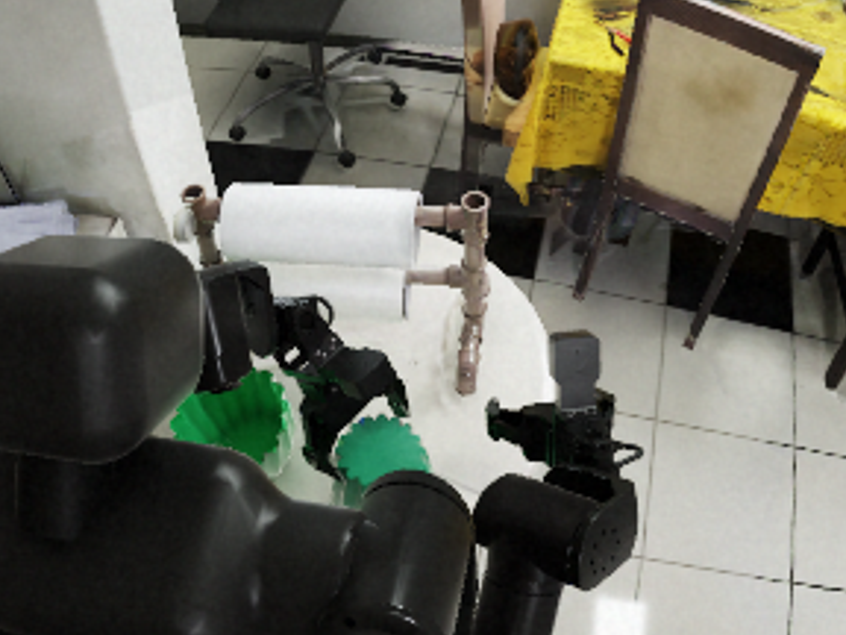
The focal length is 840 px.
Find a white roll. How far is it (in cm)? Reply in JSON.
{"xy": [371, 216], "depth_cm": 95.5}
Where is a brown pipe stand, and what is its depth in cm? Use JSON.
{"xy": [471, 207], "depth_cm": 98.2}
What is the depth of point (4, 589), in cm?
47.1
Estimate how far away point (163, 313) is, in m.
0.46
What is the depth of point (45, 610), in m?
0.47
